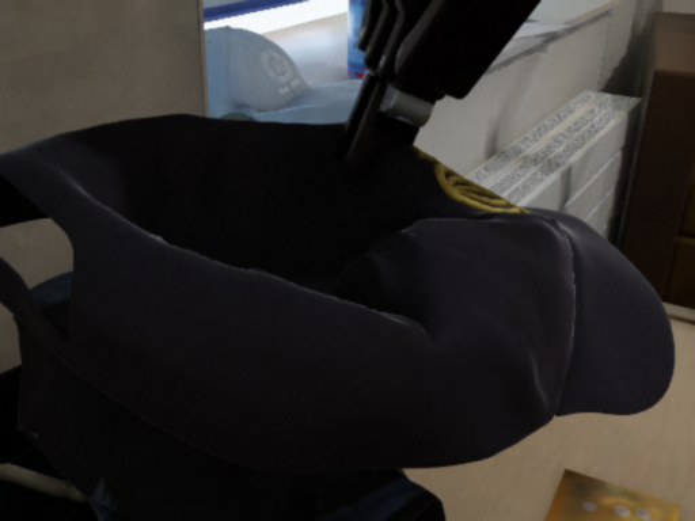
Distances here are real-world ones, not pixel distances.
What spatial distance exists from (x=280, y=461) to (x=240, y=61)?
68.7 centimetres

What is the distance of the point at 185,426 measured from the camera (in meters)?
0.208

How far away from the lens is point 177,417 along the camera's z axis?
208 millimetres

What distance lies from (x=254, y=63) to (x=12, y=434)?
51.8cm

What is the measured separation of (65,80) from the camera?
54.3cm

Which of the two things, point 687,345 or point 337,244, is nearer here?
point 337,244

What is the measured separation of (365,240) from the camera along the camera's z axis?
30.8cm

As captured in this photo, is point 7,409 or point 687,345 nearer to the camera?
point 7,409

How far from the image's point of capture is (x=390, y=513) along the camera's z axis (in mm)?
290

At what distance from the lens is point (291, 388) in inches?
7.75

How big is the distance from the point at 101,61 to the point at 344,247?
33.5 centimetres

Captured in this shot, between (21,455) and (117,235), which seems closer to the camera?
(117,235)

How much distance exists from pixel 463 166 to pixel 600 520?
81.5cm

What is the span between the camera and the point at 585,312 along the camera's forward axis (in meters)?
0.289

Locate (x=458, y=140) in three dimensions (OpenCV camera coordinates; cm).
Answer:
(16.0, -17.4, 116.4)

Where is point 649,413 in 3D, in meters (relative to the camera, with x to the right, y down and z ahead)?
(0.203, 0.103, 0.541)

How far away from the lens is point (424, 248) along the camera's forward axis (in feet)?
0.762

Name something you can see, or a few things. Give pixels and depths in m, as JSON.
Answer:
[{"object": "navy blue cap", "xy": [177, 274], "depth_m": 0.213}]
